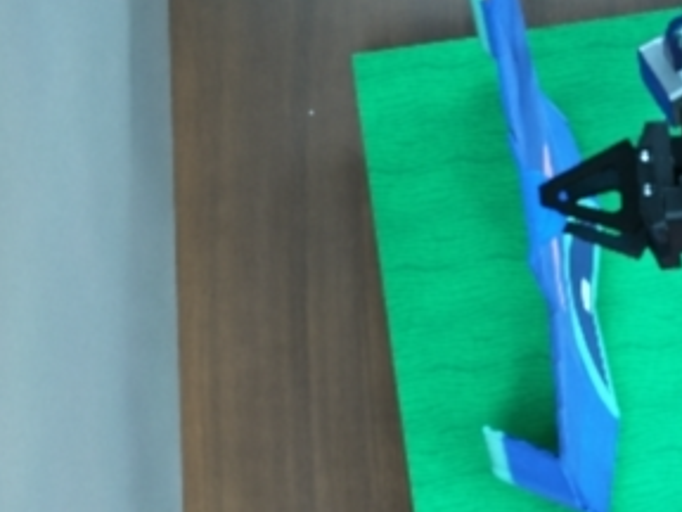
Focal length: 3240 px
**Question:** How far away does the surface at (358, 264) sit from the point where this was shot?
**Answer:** Depth: 2.37m.

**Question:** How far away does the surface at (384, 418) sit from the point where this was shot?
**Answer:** Depth: 2.32m.

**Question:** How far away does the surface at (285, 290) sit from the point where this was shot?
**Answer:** Depth: 2.37m.

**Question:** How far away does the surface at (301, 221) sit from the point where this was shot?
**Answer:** Depth: 2.39m.

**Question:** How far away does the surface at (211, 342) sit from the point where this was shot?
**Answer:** Depth: 2.35m.

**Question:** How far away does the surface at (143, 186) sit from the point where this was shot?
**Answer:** Depth: 2.21m.

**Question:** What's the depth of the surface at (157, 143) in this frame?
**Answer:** About 2.32m.

